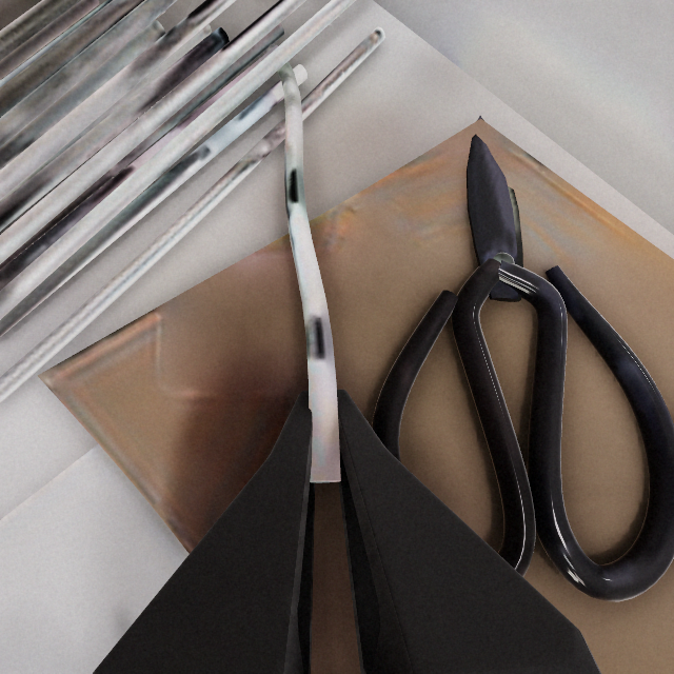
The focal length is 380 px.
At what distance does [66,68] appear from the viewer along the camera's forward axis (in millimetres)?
141

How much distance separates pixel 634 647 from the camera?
10.3 centimetres

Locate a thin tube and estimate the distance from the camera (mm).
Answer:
[269, 21], 152 mm

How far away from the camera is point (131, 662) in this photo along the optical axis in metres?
0.038

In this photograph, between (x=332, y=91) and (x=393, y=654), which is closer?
(x=393, y=654)

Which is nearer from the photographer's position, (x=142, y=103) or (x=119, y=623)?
(x=119, y=623)

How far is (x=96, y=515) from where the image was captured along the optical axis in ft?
0.398

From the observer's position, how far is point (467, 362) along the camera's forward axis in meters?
0.116

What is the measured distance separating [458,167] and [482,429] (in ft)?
0.302

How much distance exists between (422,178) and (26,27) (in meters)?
0.164

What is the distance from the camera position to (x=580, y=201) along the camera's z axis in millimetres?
134

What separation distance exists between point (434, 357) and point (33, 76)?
17.8cm

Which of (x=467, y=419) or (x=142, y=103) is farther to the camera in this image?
(x=142, y=103)

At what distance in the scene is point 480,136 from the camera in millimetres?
141

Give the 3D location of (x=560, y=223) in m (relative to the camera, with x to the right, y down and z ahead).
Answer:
(0.078, -0.039, 0.132)

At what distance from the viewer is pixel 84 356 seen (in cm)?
12.8

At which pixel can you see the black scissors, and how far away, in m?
[487,197], 0.133 m

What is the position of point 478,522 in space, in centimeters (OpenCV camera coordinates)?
(4.2, 5.5, 11.2)

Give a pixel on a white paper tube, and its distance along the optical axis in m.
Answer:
[320, 352], 0.099 m

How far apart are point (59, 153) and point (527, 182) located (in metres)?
0.177
